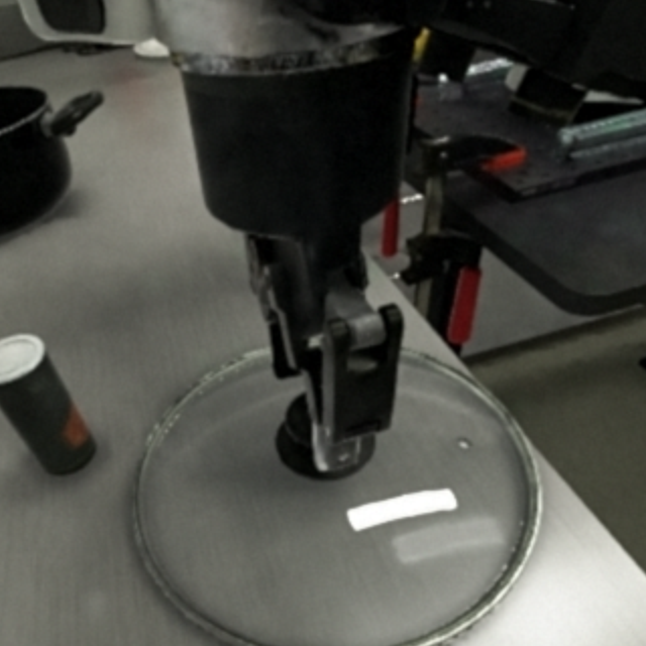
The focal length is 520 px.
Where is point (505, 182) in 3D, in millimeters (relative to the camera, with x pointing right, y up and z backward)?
(151, 103, -522)

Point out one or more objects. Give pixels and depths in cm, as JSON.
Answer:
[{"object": "black cooking pot", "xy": [13, 144], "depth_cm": 57.5}, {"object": "small spice jar", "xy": [59, 447], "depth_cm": 30.1}]

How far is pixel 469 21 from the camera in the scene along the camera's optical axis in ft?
0.58

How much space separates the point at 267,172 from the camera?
171 mm

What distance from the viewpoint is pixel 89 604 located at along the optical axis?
0.24 metres

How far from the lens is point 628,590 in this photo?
253 millimetres

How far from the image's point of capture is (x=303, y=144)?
6.56 inches

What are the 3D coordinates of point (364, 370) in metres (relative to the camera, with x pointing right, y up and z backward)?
(0.012, -0.021, -0.180)

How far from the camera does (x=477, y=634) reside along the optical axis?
9.18 inches

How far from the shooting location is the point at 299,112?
16.2 cm

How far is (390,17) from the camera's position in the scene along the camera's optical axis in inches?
6.04
